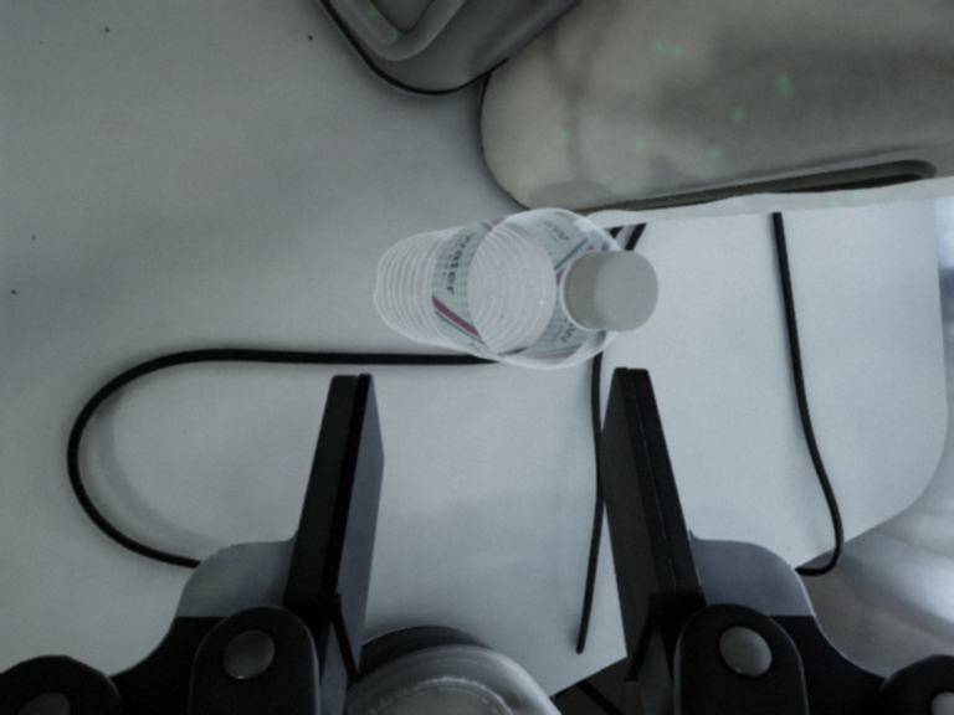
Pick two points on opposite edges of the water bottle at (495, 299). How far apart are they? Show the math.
Actual size: about 5.7 cm
Opposite edges: (493, 359), (499, 217)
Size in pixels = sqrt((499 - 493)^2 + (359 - 217)^2) = 142 px
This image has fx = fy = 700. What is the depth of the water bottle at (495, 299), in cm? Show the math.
Depth = focal length * actual size / size in pixels = 700 * 5.7 / 142 = 28.1 cm
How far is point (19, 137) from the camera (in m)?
0.318
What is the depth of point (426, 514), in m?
0.421
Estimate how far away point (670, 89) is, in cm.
26.0
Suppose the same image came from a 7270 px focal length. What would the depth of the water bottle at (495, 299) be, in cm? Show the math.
Depth = focal length * actual size / size in pixels = 7270 * 5.7 / 142 = 291.8 cm
